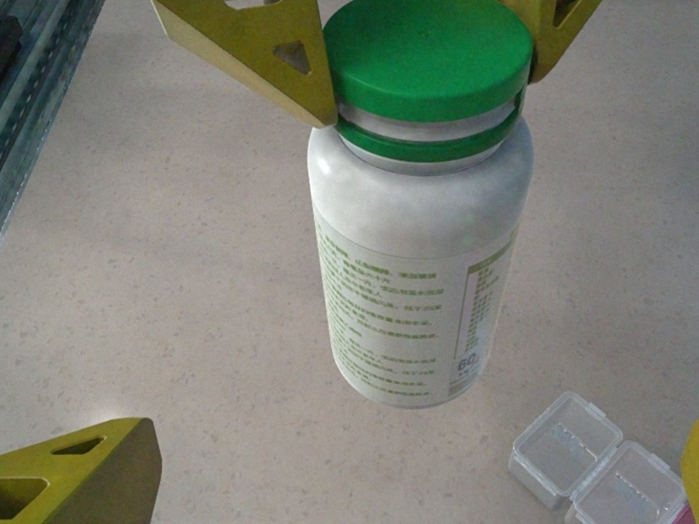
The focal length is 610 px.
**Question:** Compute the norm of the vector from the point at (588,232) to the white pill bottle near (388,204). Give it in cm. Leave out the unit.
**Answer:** 25.6

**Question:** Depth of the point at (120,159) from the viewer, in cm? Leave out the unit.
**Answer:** 40.4

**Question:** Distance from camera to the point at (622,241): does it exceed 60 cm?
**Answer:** No.

